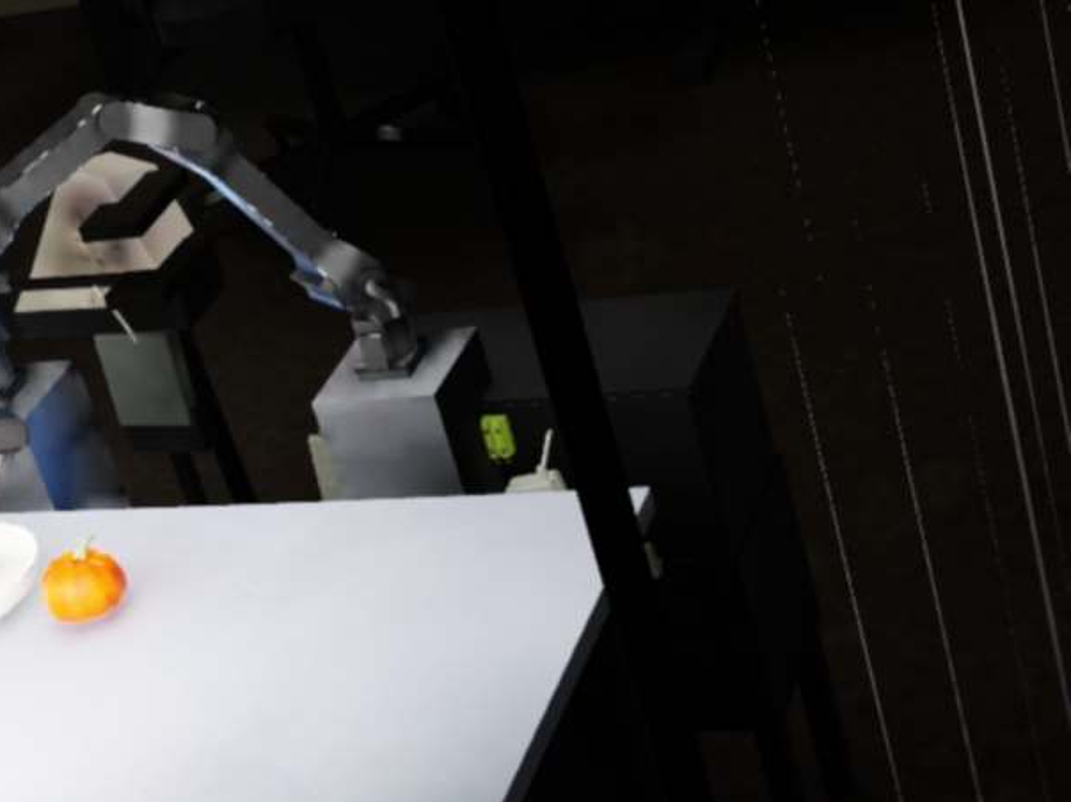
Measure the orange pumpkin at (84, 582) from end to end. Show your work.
True span ≈ 7.9 cm
Opposite edges: (47, 611), (115, 560)
Span in pixels = sqrt((115 - 47)^2 + (611 - 560)^2) = 85 px
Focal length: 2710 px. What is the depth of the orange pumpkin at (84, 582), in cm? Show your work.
Distance from the camera = focal length * true span / span in pixels = 2710 * 7.9 / 85 = 251.9 cm
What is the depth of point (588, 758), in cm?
309.2
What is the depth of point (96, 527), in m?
2.707
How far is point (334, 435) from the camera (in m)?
2.828
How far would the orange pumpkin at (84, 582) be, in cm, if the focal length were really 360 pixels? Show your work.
Distance from the camera = focal length * true span / span in pixels = 360 * 7.9 / 85 = 33.5 cm
